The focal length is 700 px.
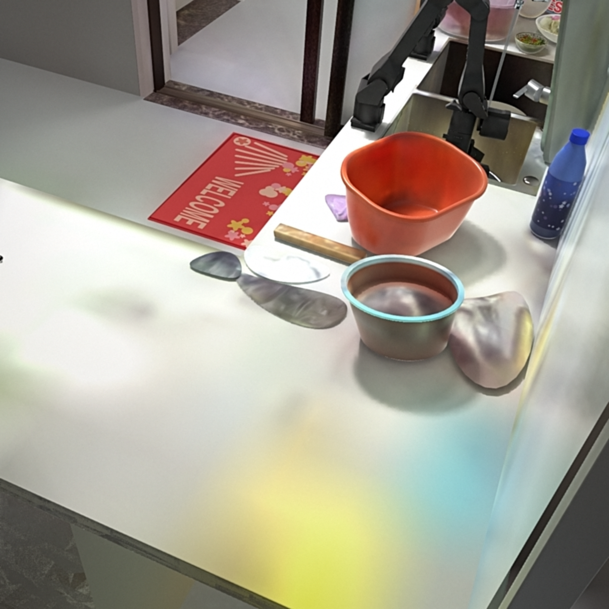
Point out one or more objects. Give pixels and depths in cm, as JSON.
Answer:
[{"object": "orange plastic basin", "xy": [419, 200], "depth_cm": 144.3}, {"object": "long wooden bar", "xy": [341, 255], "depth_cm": 128.6}, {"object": "reddish-brown bucket", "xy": [382, 291], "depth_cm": 111.8}, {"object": "blue plastic bottle", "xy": [568, 184], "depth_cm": 129.8}]

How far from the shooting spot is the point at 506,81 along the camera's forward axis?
2.104m

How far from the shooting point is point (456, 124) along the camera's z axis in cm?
160.9

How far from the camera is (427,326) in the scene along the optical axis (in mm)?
1057

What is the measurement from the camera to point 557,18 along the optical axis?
2.219 m

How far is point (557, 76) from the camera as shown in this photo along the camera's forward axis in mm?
1488

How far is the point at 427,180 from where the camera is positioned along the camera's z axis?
142.4cm

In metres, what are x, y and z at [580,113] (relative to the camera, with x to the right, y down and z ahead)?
(0.646, -0.446, 1.643)

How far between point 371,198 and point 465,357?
423 millimetres

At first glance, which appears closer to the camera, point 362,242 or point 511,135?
point 362,242

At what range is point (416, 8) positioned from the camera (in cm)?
255.9

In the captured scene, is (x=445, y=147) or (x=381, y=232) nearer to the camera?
(x=381, y=232)

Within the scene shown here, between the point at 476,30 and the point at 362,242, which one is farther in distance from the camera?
the point at 476,30

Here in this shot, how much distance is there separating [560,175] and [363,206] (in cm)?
37.3

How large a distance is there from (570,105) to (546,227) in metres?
0.389

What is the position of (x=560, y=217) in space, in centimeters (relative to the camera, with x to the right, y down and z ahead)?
(49.1, -16.7, 135.0)

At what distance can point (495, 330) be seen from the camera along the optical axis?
1.158 meters

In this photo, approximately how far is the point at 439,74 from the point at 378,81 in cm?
61.4
